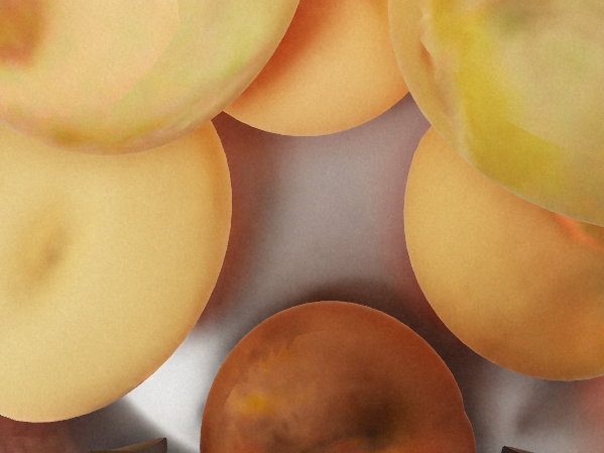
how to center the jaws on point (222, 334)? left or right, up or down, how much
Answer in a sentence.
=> Lining the jaws up with point (222, 334) requires a translation of 3.3 centimetres left and 3.0 centimetres up.
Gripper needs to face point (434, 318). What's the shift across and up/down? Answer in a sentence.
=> Aiming the tool tip at point (434, 318) without moving forward requires 3.1 centimetres right and 3.5 centimetres up.
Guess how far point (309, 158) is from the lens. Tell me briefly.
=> Point (309, 158) sits 22.9 centimetres from the camera.
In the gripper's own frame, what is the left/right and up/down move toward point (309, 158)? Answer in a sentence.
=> Relative to where the gripper currently aims, point (309, 158) lies 0.7 centimetres left and 8.3 centimetres up.
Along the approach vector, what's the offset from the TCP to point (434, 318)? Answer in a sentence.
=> Along where the gripper points, the separation between its tips and point (434, 318) is 0.7 centimetres.
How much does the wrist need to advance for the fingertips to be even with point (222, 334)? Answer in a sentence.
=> The approach depth from the fingertips to point (222, 334) is about 0.7 centimetres.
